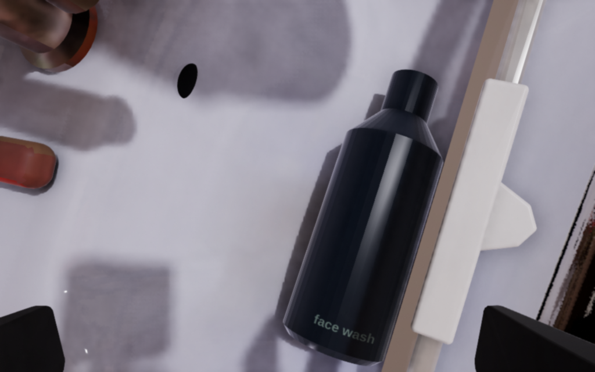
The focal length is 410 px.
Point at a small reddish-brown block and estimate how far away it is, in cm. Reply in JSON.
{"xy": [33, 168], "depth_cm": 18.8}
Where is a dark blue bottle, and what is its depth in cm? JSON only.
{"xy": [397, 201], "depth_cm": 21.5}
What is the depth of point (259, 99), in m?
0.248
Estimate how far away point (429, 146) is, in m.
0.222
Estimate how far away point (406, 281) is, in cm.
22.6
